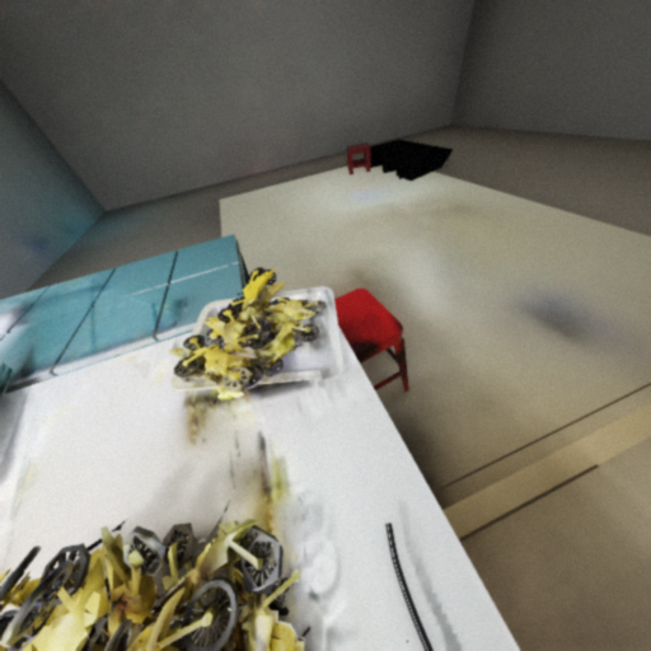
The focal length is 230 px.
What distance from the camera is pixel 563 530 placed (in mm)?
722

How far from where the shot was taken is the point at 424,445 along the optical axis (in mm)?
936

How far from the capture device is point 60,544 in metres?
0.268

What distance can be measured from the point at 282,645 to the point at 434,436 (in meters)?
0.938

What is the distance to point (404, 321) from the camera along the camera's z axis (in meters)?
1.408

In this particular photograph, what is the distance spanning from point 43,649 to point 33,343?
65.2 centimetres

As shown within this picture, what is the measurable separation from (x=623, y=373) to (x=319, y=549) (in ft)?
5.075

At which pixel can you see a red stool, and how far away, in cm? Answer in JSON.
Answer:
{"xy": [374, 338], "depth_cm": 79.8}

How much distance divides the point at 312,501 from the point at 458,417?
0.957 m

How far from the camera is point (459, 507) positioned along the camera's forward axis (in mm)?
792

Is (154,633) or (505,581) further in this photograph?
(505,581)

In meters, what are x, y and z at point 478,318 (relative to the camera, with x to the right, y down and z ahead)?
(0.897, -0.041, 1.342)

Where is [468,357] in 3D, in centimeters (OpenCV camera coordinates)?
(73.5, 16.7, 117.7)

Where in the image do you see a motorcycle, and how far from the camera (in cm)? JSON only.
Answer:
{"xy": [238, 324], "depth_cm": 38.8}

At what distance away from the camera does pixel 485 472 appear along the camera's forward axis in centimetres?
84.9

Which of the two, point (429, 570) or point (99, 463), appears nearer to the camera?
point (429, 570)

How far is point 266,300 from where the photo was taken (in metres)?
0.486

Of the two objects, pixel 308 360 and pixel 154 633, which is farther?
pixel 308 360

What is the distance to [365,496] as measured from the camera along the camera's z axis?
259 millimetres
